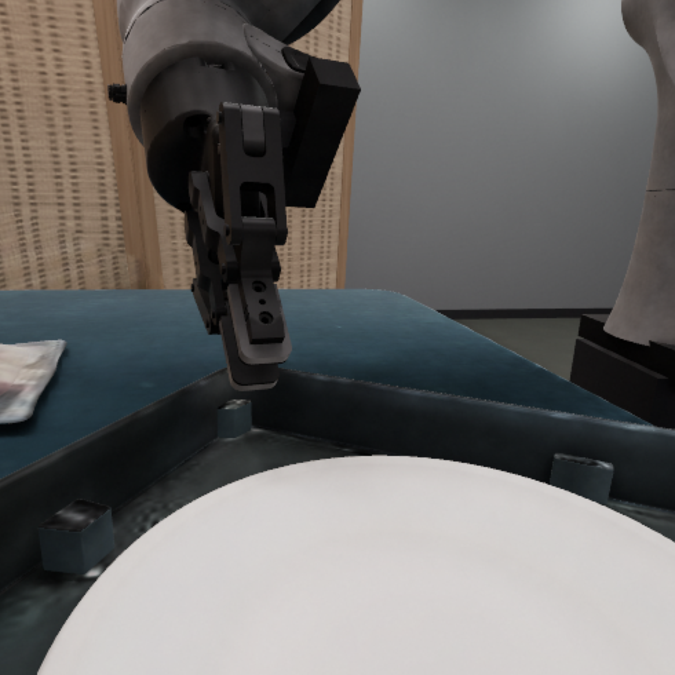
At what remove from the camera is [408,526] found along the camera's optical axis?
209 mm

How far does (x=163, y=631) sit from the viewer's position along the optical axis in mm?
145

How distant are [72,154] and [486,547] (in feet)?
2.968

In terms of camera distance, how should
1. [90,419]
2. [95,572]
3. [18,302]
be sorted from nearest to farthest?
[95,572], [90,419], [18,302]

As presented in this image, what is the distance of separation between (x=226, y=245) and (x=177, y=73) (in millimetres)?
111

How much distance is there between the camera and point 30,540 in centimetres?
17.8

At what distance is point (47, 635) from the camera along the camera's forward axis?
0.153 meters

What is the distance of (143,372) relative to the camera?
419 millimetres

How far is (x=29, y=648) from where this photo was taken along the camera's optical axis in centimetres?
14.8

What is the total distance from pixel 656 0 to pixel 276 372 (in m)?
0.522

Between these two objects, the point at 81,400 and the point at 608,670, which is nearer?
the point at 608,670

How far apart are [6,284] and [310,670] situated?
941 millimetres

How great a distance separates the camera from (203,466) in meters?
0.259

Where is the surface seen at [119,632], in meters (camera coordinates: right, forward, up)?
(-0.061, 0.137, -0.082)

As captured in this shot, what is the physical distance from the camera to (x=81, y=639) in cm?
13.0

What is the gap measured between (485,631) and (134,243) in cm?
88.2

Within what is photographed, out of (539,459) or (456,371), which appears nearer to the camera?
(539,459)

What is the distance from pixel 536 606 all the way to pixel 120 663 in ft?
0.439

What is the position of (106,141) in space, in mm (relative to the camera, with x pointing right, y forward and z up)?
(-392, 849, 332)

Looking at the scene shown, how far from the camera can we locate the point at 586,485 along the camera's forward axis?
244 millimetres

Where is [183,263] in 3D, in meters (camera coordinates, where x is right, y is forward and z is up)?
(-0.297, 0.967, 0.141)

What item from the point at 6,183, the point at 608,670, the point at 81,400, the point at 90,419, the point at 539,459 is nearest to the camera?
the point at 608,670
